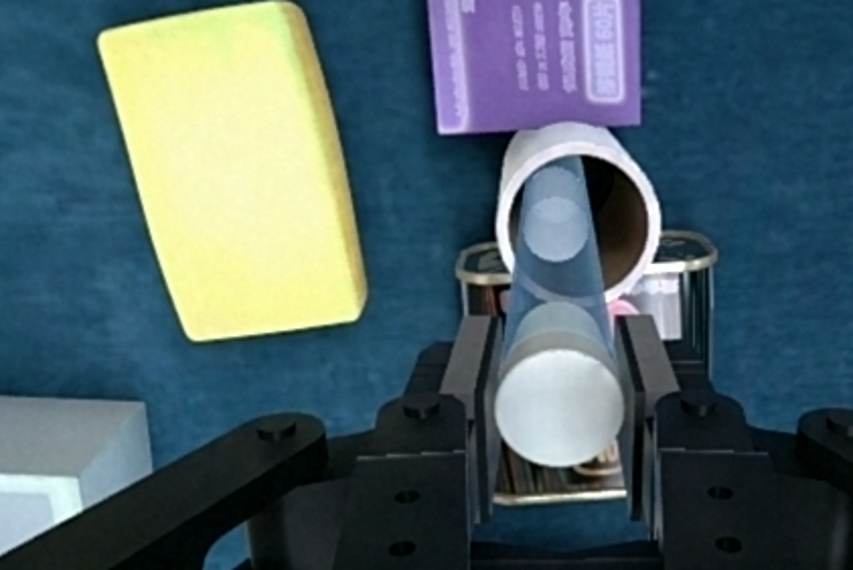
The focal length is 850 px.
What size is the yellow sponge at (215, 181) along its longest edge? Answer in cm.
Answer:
10.8 centimeters
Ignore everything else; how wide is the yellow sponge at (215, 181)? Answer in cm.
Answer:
7.1 centimeters
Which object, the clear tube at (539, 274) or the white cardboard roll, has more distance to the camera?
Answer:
the white cardboard roll
